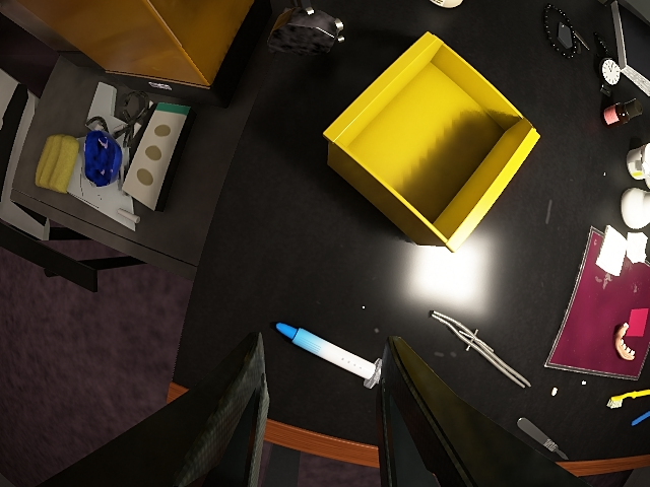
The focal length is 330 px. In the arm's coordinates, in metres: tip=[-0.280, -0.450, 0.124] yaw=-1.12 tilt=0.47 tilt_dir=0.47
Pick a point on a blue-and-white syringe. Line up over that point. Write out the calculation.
Blue-and-white syringe: at (330, 352)
Where the gripper would land: (322, 277)
Offset right in the image ≈ 0.008 m
Offset up in the image ≈ -0.063 m
Image right, in the arm's axes = (cos(yaw), sin(yaw)) = (cos(-1.12), sin(-1.12)) = (0.436, -0.900)
Image up, in the arm's axes = (-sin(yaw), cos(yaw)) = (0.900, 0.436)
Move = offset right × image right + offset up × image up = 0.008 × (0.436, -0.900) + (-0.063) × (0.900, 0.436) = (-0.053, -0.035) m
Goal = tip + move = (-0.280, -0.450) + (-0.053, -0.035) = (-0.333, -0.485) m
Distance to move = √((-0.053)² + (-0.035)²) = 0.064 m
Lined up before moving (within 0.02 m)? 0.064 ≥ 0.02, so no
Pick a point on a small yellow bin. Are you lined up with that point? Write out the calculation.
Small yellow bin: at (445, 126)
Where the gripper would land: (322, 277)
Offset right in the image ≈ 0.111 m
Offset up in the image ≈ 0.142 m
Image right, in the arm's axes = (cos(yaw), sin(yaw)) = (cos(-1.12), sin(-1.12)) = (0.436, -0.900)
Image up, in the arm's axes = (-sin(yaw), cos(yaw)) = (0.900, 0.436)
Move = offset right × image right + offset up × image up = 0.111 × (0.436, -0.900) + 0.142 × (0.900, 0.436) = (0.176, -0.038) m
Goal = tip + move = (-0.280, -0.450) + (0.176, -0.038) = (-0.104, -0.488) m
Distance to move = √(0.176² + (-0.038)²) = 0.180 m
Lined up (within 0.02 m)? 0.180 ≥ 0.02, so no
